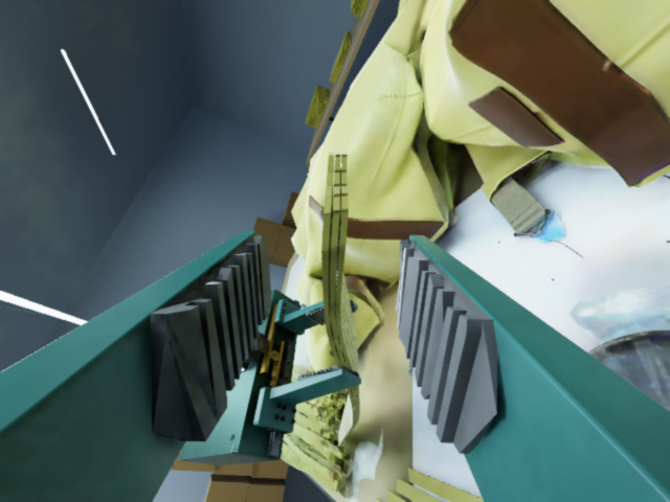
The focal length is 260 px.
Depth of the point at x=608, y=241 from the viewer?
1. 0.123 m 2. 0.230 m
2.
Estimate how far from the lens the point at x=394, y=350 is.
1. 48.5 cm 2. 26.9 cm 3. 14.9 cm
1.
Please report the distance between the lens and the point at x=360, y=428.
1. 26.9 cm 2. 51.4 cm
2.
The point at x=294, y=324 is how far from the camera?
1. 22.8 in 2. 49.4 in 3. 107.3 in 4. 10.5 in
4.
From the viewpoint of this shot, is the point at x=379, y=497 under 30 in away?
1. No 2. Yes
2.
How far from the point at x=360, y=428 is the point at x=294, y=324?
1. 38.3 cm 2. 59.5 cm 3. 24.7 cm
1.
